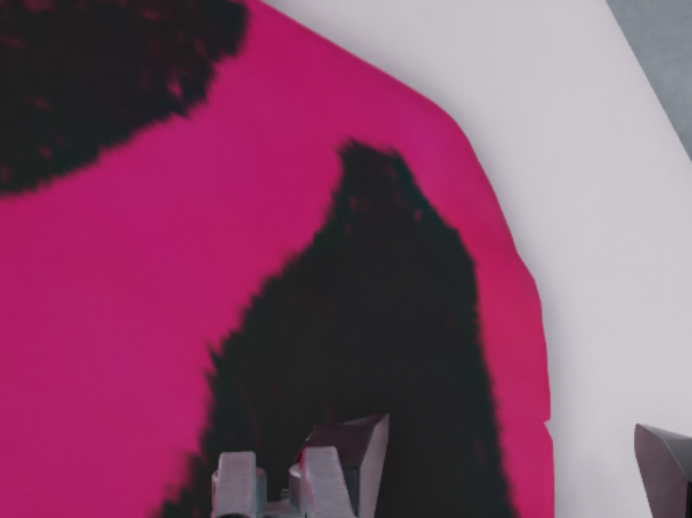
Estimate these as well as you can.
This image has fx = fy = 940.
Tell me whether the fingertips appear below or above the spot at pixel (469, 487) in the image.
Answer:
Above
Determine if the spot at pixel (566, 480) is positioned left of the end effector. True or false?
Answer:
False
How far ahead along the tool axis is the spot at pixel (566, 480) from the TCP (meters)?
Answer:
0.030m
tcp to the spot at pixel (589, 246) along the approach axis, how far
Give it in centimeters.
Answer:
6.5cm
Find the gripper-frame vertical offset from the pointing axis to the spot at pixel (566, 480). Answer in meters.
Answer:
0.024m down
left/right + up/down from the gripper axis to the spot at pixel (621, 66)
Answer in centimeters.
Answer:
3.9cm to the right, then 9.5cm up
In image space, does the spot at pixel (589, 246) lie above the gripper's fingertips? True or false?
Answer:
True
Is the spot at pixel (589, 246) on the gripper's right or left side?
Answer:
Right
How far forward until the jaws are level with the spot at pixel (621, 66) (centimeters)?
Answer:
9.9cm
